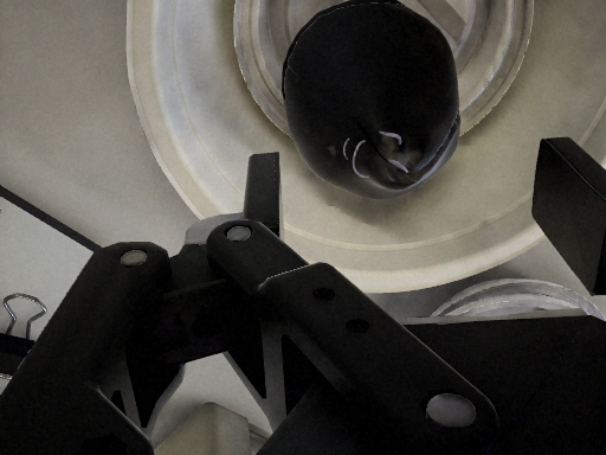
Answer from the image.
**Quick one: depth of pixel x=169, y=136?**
Approximately 18.8 cm.

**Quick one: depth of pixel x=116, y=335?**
Approximately 10.0 cm.

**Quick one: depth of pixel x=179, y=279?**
Approximately 12.0 cm.

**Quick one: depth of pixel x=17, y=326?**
Approximately 27.0 cm.

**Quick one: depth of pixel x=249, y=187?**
Approximately 14.5 cm.

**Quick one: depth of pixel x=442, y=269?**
Approximately 22.1 cm.

